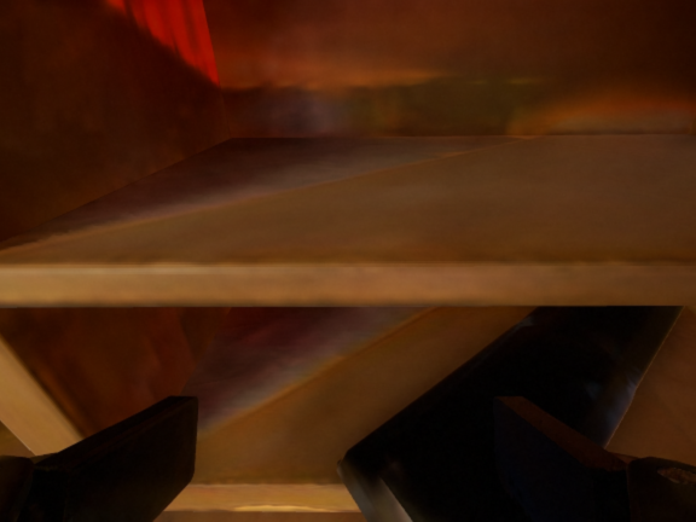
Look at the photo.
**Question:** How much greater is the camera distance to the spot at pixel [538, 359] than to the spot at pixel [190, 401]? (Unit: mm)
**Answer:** 27

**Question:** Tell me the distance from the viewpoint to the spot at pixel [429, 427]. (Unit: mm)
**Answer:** 92

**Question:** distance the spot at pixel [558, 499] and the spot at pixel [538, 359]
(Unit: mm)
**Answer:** 67

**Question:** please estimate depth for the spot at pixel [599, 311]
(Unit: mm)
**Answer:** 140

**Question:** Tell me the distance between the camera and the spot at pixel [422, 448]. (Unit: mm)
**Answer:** 86

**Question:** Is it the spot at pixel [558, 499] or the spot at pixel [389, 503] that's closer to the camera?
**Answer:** spot at pixel [558, 499]

